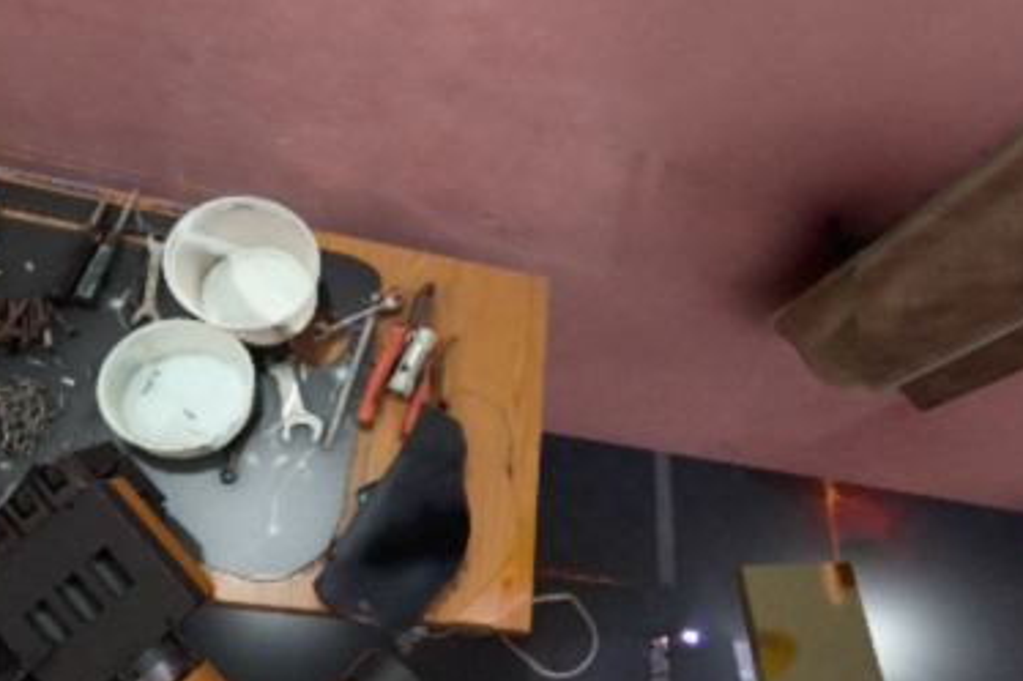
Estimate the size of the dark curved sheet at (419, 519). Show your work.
True size ≈ 22.0 cm
Edge pixels: (359, 620), (467, 441)
Size in the image = √((467 − 359)² + (620 − 441)²) = 209 px
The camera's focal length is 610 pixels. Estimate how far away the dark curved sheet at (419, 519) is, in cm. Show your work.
Depth = focal length × true size / size in the image = 610 × 22.0 / 209 = 64.2 cm
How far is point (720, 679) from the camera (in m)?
1.44
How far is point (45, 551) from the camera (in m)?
0.44
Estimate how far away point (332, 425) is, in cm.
67.7
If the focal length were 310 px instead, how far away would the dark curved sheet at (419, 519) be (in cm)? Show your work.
Depth = focal length × true size / size in the image = 310 × 22.0 / 209 = 32.6 cm
